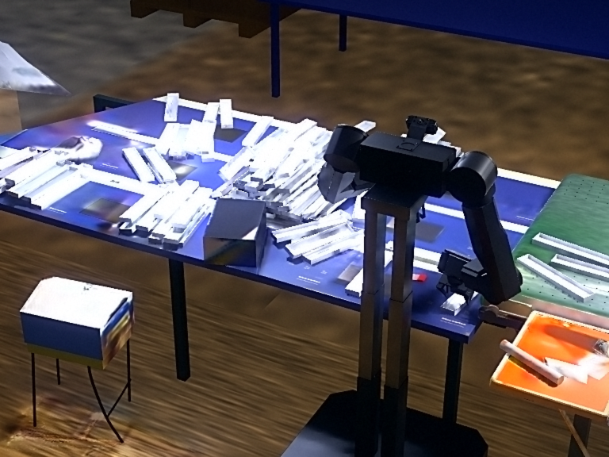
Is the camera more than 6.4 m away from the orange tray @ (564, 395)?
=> no
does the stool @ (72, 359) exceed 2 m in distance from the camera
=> yes
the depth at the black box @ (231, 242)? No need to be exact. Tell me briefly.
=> 3.8 m or so.
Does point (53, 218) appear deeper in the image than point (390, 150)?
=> yes
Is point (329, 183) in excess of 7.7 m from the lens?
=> no
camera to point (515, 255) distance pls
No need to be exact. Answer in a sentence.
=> The depth is 3.6 m.
